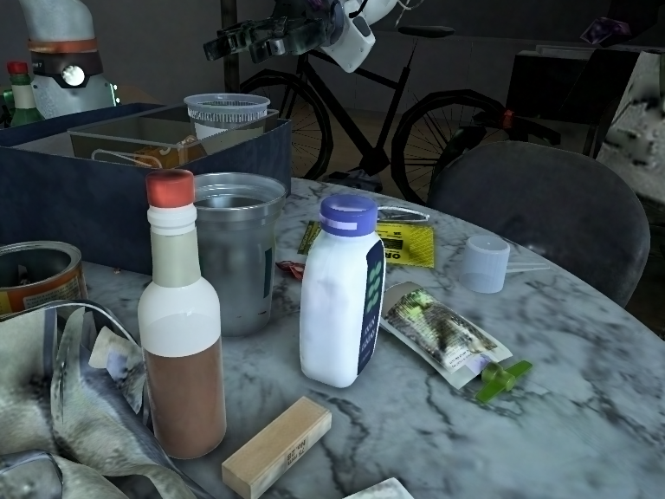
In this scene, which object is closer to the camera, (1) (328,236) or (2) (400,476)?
(2) (400,476)

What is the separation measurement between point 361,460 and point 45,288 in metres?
0.27

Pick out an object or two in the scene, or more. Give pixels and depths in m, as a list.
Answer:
- wooden block [244,468]: 0.285 m
- brown sauce bottle [185,409]: 0.288 m
- white bottle [338,347]: 0.347 m
- food pouch [447,348]: 0.398 m
- bicycle [508,117]: 2.307 m

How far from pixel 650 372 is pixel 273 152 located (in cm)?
48.8

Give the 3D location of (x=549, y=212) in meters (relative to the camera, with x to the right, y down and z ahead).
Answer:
(0.392, -0.066, 0.894)

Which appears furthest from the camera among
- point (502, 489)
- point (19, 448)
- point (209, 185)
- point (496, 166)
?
point (496, 166)

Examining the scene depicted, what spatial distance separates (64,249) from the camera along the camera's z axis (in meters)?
0.43

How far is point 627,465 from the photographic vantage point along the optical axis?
1.051ft

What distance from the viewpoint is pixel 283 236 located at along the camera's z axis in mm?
629

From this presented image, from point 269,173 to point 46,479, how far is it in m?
0.49

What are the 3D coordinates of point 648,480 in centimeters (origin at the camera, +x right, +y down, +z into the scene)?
(19.8, 14.5, 31.0)

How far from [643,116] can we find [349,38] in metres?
1.34

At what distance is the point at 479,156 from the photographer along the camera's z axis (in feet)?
3.22

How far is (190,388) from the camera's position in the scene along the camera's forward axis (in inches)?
11.14

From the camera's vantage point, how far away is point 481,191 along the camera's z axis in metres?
0.98

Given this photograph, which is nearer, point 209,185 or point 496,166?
point 209,185

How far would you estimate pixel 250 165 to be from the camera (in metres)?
0.61

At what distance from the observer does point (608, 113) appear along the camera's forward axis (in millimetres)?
2037
